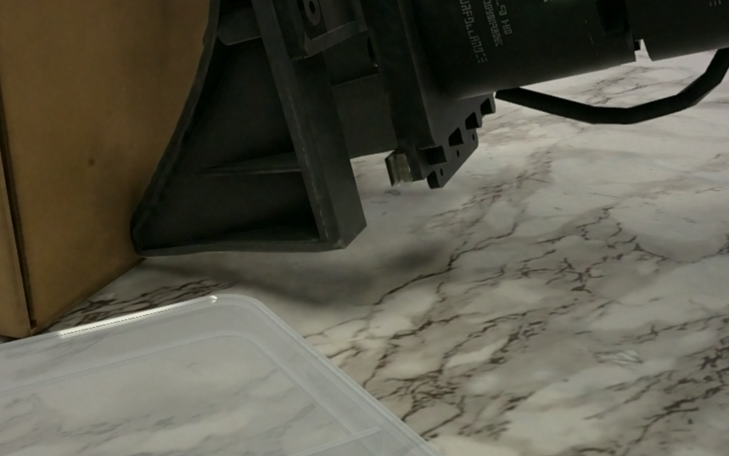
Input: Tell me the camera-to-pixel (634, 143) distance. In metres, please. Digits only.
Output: 0.442
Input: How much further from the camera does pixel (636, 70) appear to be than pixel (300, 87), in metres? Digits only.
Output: 0.359
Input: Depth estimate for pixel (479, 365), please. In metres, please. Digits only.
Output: 0.244
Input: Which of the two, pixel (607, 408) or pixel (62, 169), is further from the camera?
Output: pixel (62, 169)
